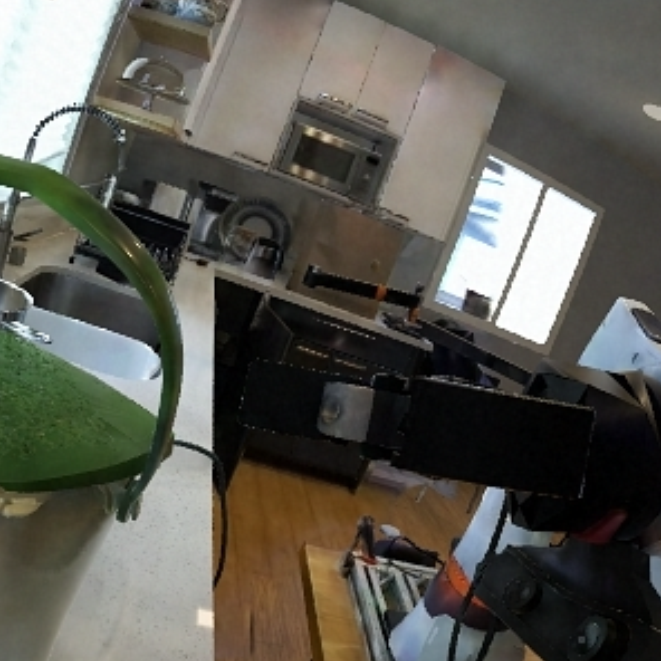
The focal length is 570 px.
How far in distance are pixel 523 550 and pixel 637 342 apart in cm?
12.5

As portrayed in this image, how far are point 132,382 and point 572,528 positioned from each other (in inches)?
33.13

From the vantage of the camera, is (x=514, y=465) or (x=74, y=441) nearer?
(x=514, y=465)

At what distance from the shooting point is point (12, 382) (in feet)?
0.85

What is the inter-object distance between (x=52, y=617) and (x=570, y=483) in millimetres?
285

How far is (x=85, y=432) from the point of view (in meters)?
0.26

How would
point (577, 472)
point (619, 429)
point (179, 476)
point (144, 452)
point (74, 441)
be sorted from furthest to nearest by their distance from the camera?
1. point (179, 476)
2. point (144, 452)
3. point (74, 441)
4. point (619, 429)
5. point (577, 472)

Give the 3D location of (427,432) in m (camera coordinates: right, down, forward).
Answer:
(0.027, 0.027, 0.151)

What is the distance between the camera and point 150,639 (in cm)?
41.4

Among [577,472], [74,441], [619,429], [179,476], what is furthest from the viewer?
[179,476]

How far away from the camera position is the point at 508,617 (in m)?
0.25

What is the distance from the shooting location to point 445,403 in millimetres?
151

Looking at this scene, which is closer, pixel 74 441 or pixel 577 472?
pixel 577 472

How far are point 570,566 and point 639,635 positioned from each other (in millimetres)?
68

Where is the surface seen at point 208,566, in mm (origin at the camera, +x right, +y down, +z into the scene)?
(-123, 248, 549)

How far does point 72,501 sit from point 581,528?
0.23 meters

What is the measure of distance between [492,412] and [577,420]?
2.6cm

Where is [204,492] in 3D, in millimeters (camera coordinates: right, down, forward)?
(-158, 208, 688)

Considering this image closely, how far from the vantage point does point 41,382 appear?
0.28 meters

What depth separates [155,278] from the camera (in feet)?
0.76

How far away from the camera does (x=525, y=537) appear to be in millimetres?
648

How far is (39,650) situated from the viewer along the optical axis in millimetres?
272
